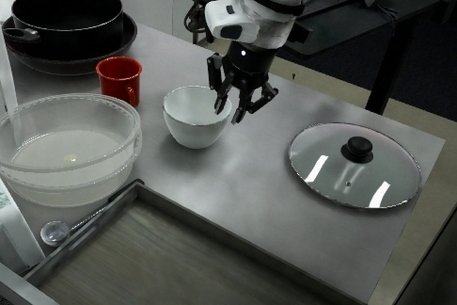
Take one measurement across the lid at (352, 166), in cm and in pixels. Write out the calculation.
Physical span: about 24.5 cm
Edges: (289, 145), (419, 188)
Apparent span = sqrt((419 - 289)^2 + (188 - 145)^2) = 137 px
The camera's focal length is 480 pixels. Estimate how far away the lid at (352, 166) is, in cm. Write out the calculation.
Distance from the camera = focal length * physical span / apparent span = 480 * 24.5 / 137 = 85.8 cm
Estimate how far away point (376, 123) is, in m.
1.02
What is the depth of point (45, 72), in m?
1.08
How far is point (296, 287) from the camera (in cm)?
70.2
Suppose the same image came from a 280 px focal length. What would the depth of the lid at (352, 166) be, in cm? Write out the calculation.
Distance from the camera = focal length * physical span / apparent span = 280 * 24.5 / 137 = 50.1 cm
